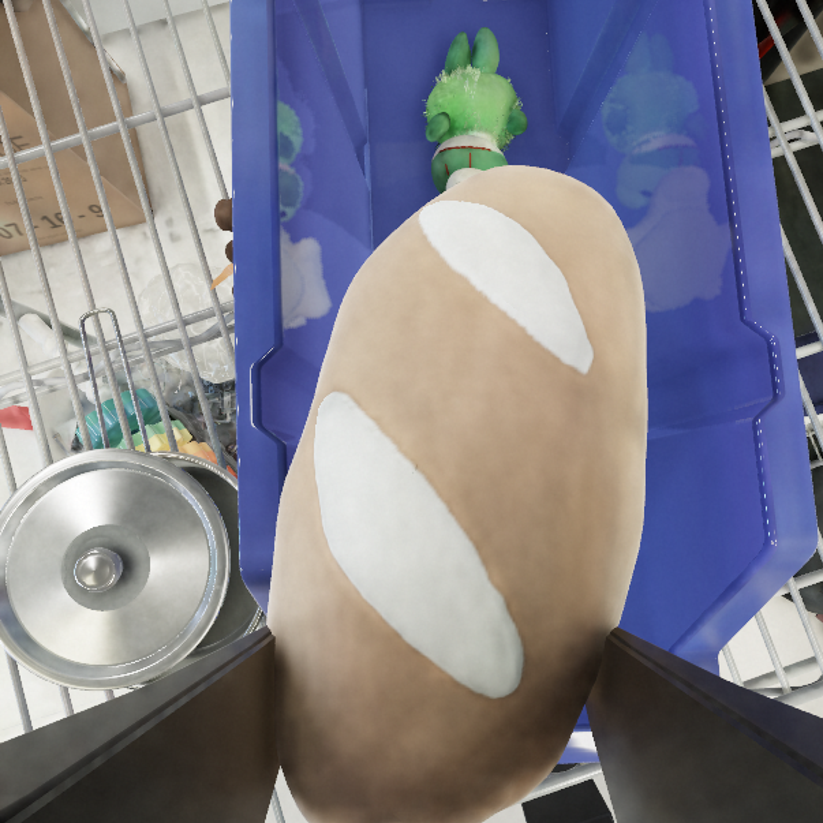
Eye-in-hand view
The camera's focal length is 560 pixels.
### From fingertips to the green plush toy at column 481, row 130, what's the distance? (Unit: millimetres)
approx. 230 mm

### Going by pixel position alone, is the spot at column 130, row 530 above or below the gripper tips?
above

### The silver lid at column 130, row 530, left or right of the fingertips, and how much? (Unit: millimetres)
left by 128 mm

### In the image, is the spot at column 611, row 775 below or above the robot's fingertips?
below

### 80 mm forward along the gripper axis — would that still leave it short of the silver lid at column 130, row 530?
yes

